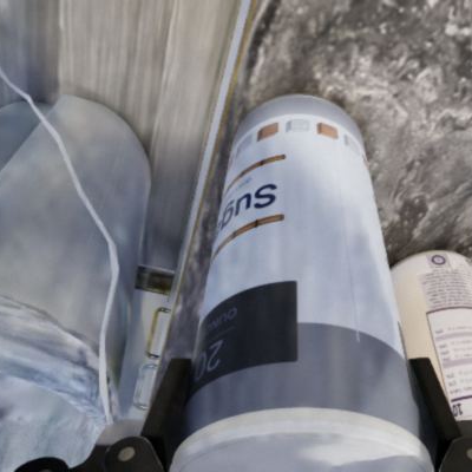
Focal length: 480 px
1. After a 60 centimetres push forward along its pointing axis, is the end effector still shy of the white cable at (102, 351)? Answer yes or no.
no
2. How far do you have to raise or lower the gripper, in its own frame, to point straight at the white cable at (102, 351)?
The gripper should go 21.5 centimetres down.
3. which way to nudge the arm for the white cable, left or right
Left, I think.
